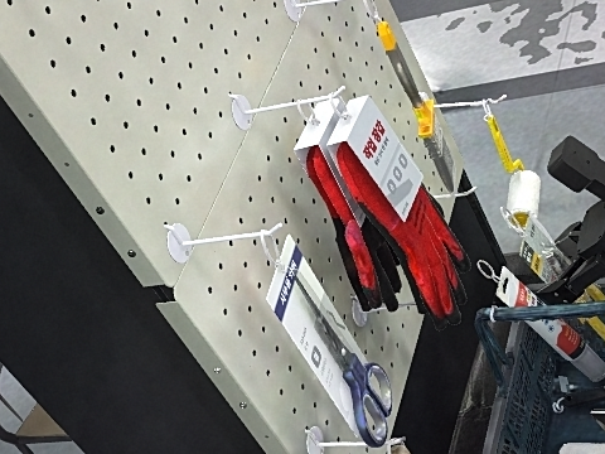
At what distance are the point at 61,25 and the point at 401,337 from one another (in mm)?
619

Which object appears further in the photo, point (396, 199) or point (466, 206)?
point (466, 206)

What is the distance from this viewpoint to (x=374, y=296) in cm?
115.4

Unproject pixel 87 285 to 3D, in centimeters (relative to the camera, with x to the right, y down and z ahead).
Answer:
(-18.0, 4.9, 97.9)

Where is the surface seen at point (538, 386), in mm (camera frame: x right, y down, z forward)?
(314, 212, 1560)

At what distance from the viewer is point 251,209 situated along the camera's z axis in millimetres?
1107

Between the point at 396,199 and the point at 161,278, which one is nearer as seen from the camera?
the point at 161,278

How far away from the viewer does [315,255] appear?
1204 millimetres

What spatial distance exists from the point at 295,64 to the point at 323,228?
173 mm

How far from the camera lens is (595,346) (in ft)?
5.330

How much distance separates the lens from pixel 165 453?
1045 mm

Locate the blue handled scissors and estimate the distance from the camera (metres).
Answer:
(300, 312), 1.002 metres

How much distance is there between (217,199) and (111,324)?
150 millimetres

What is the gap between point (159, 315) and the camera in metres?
1.060

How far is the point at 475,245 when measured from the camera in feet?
5.667

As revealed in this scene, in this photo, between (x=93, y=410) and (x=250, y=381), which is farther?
(x=250, y=381)

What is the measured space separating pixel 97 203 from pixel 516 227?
771 mm

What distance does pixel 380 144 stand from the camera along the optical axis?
1.108 m

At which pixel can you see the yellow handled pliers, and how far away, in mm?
(555, 260), 1404 mm
